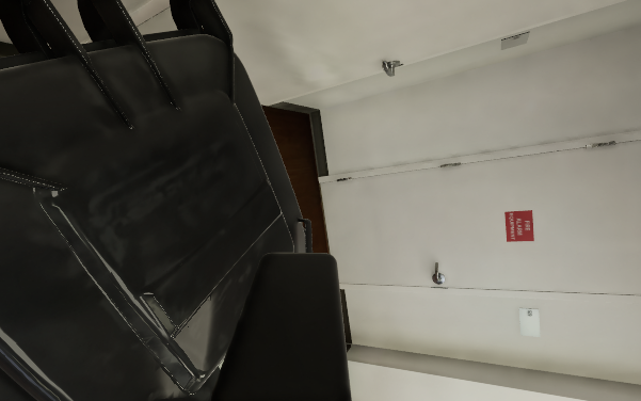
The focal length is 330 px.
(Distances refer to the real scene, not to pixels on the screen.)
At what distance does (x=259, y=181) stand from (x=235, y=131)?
0.252 ft

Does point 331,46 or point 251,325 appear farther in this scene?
point 331,46

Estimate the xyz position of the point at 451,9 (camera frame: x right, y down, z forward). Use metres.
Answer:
(0.462, -0.681, 1.248)

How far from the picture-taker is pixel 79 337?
26.1 cm

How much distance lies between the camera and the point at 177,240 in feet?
1.095

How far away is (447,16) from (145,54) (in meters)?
1.281

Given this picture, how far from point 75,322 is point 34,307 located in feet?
0.107

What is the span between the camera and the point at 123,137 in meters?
0.304

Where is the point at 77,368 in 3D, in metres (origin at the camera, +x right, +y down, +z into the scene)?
(-0.206, 0.142, 0.258)

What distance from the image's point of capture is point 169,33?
0.421 metres

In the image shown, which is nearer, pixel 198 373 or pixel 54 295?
pixel 54 295

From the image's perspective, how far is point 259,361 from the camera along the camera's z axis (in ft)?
0.388

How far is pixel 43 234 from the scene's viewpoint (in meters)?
0.246

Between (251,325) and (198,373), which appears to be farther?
(198,373)

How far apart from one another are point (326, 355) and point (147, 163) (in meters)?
0.276

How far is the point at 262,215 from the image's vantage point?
1.505ft

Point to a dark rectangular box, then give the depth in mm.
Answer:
(273,362), 118 mm

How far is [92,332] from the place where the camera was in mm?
269
